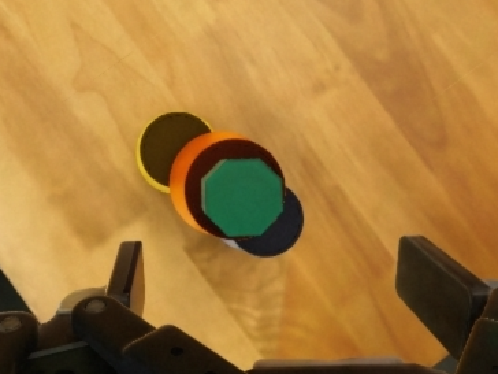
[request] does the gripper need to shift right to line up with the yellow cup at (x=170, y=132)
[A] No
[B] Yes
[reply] [A] No
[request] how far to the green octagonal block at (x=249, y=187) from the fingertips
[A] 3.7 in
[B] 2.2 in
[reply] [B] 2.2 in
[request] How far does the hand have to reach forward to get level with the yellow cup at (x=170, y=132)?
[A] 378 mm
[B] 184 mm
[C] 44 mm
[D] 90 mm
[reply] [B] 184 mm
